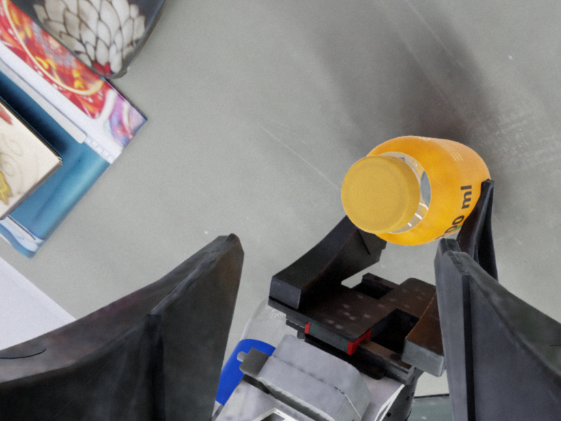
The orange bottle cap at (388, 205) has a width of 4.0 centimetres.
